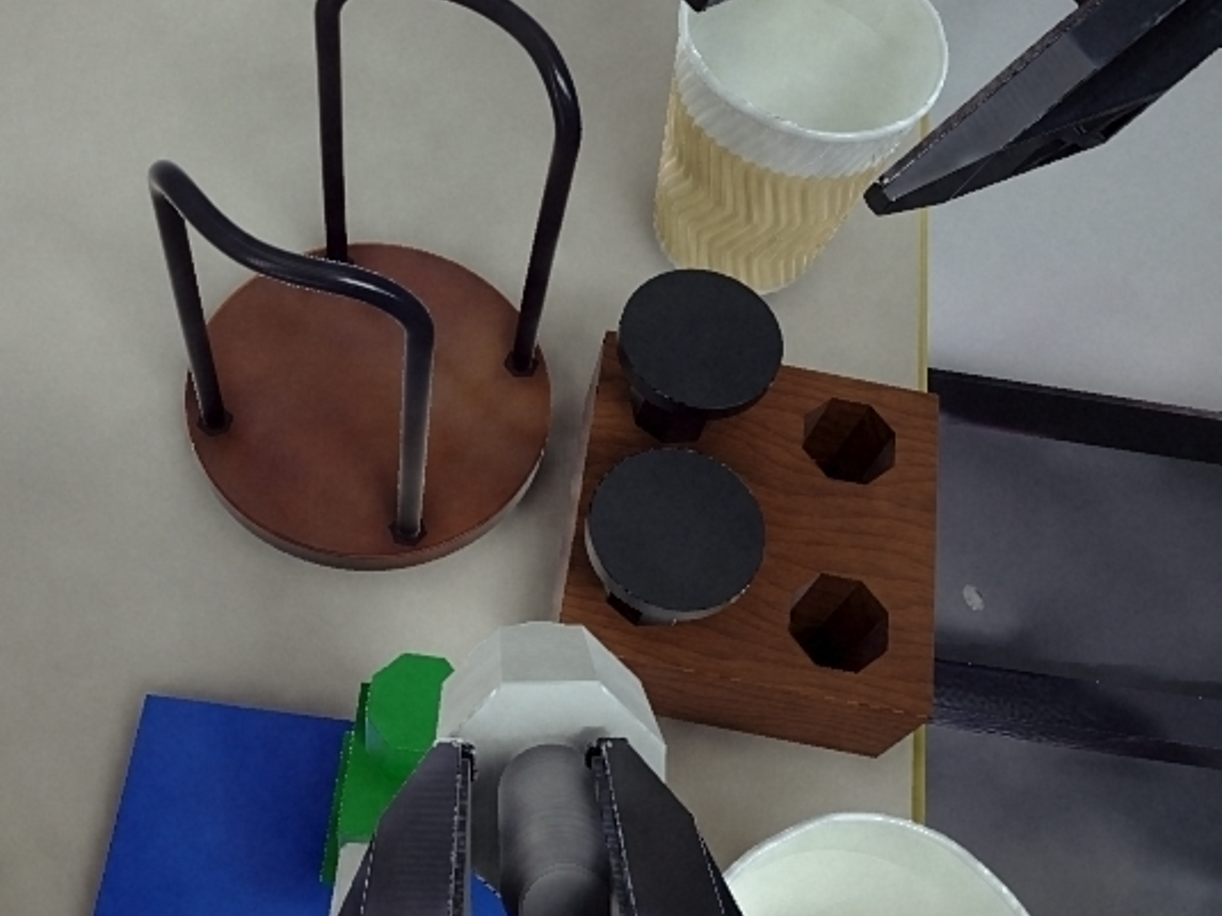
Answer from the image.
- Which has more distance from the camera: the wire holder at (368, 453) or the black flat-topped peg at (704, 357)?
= wire holder
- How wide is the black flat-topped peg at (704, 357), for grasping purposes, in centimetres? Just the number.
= 4.0
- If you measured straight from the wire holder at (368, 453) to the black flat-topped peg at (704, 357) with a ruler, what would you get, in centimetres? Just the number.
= 10.1
